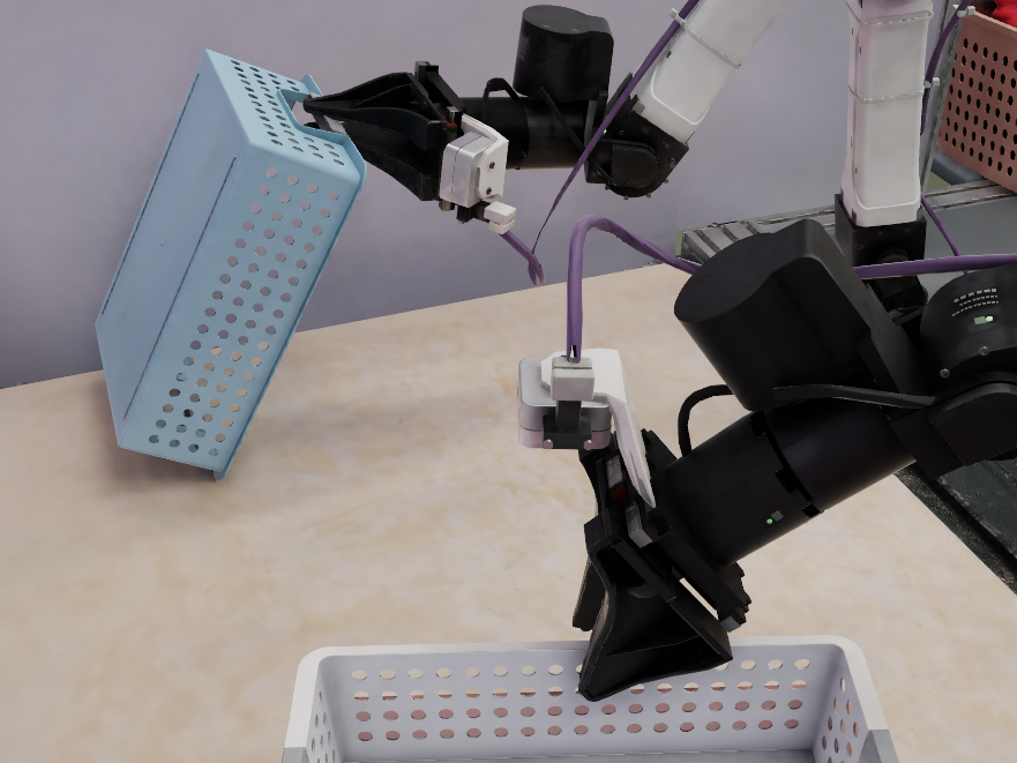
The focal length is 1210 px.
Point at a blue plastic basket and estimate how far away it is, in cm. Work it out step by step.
Location: (156, 337)
Opposite edges: (149, 454), (298, 82)
Size in the image = sqrt((298 - 149)^2 + (454 - 82)^2) = 401 px
True size ≈ 31.5 cm
Depth = focal length * true size / size in the image = 1210 * 31.5 / 401 = 95.0 cm
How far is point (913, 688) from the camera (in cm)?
83.0
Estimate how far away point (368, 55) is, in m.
1.10
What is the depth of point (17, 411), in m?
1.05
